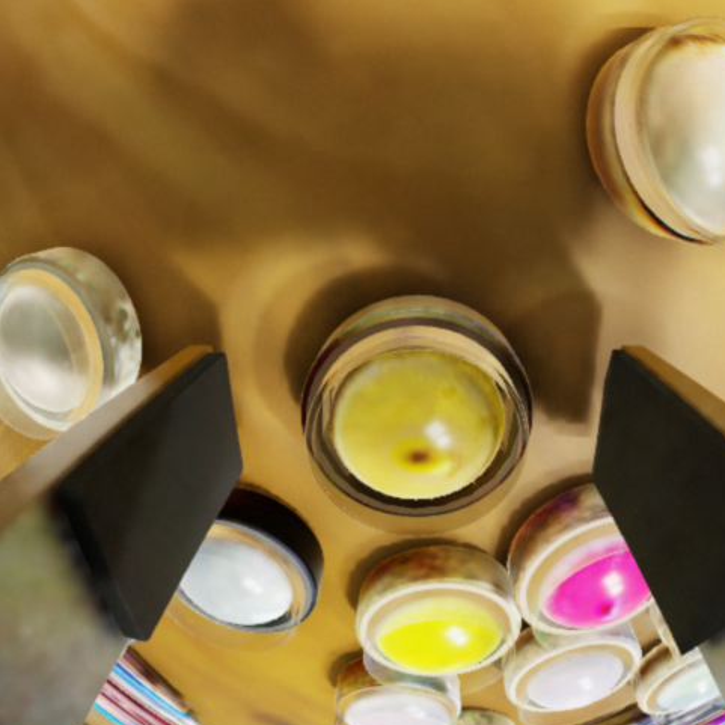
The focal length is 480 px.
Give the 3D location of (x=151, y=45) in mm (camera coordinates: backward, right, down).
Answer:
(-69, -40, -58)

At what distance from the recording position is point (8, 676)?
2.7 cm

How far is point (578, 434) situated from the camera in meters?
0.087

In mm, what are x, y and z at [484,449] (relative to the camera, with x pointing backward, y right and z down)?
(-73, 19, 14)

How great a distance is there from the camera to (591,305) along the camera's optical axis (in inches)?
3.07

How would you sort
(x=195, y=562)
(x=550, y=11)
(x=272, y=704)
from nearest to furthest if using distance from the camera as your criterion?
1. (x=550, y=11)
2. (x=195, y=562)
3. (x=272, y=704)

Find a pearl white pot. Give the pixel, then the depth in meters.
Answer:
(718, 122), 0.048 meters

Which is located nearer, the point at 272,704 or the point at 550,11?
the point at 550,11

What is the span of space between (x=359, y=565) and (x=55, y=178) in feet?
0.354

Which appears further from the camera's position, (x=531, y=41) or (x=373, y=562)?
(x=373, y=562)

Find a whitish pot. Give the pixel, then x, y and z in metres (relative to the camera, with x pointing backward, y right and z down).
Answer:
(53,380), at (-0.076, -0.057, 0.003)

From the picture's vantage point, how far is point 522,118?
6.9 centimetres

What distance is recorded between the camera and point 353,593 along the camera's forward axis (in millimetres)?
108

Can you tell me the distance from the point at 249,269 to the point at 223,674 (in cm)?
13.0

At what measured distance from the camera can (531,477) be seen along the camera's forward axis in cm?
9.1

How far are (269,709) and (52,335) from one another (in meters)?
0.142

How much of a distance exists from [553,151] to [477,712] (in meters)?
0.157

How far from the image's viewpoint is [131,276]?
0.085m

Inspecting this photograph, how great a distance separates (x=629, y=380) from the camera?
6.2 cm
